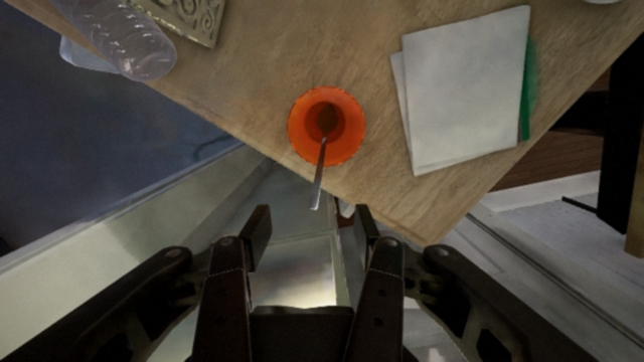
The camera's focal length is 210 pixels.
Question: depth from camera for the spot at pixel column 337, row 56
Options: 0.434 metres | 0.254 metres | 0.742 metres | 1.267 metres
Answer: 0.254 metres

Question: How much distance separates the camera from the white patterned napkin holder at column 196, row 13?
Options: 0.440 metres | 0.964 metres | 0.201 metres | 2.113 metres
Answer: 0.201 metres

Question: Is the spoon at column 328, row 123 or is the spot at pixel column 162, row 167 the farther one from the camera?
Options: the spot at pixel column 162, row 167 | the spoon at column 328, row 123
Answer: the spot at pixel column 162, row 167

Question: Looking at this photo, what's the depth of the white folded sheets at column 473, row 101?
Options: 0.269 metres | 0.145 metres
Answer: 0.269 metres

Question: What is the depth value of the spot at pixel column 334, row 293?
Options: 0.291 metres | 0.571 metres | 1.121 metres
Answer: 0.291 metres

